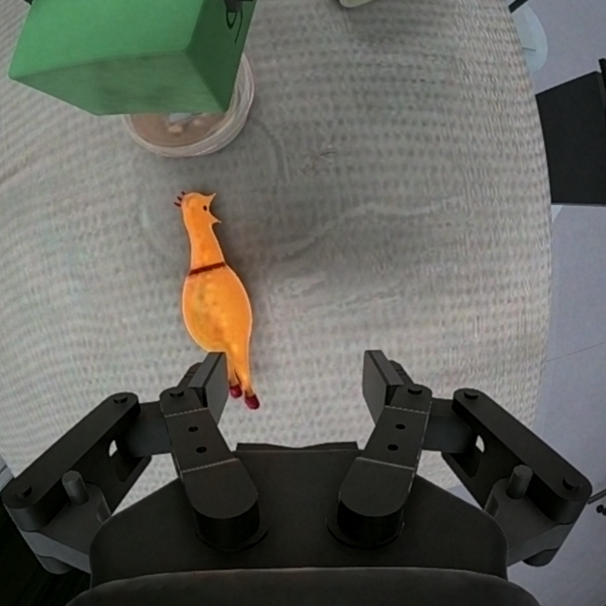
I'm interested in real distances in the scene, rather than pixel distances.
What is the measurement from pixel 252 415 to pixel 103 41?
261 mm

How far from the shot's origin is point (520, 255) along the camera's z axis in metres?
0.248

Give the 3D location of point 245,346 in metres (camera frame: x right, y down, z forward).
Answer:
(-0.036, 0.028, 0.219)

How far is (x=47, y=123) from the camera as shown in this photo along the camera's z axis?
20.6cm

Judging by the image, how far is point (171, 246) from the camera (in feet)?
0.777

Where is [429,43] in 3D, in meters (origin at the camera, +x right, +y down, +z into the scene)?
(0.098, -0.200, 0.207)

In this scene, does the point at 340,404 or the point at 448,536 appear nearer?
the point at 448,536

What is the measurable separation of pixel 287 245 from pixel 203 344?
0.288 ft

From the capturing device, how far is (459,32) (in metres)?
0.204

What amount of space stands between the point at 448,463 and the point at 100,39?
17.5 centimetres

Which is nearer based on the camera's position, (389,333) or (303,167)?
(303,167)

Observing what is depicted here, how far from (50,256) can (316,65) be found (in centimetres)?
25.2

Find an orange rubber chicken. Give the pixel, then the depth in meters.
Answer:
(213,298), 0.206 meters

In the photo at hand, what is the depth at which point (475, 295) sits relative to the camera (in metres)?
0.255

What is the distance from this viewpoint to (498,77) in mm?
213

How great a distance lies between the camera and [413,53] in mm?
209

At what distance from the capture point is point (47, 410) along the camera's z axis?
265mm

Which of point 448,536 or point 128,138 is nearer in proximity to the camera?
point 448,536
